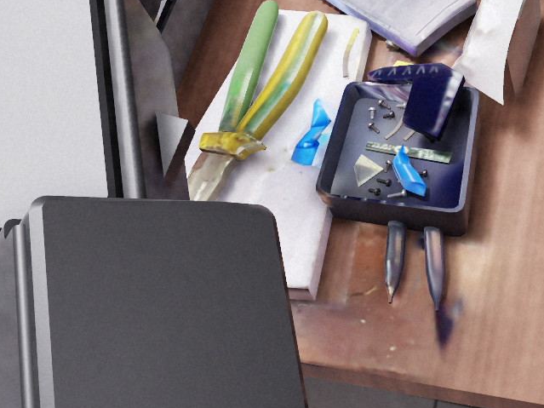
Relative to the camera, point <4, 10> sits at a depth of 34.9 cm.
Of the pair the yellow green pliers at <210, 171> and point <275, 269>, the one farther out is the yellow green pliers at <210, 171>.
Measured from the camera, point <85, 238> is 28.2 cm away.
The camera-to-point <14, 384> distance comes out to 27.4 cm.
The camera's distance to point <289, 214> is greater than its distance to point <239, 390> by 35.1 cm.
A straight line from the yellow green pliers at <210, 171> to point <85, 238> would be 37.3 cm long.
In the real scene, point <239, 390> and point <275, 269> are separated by 4.1 cm, point to point.
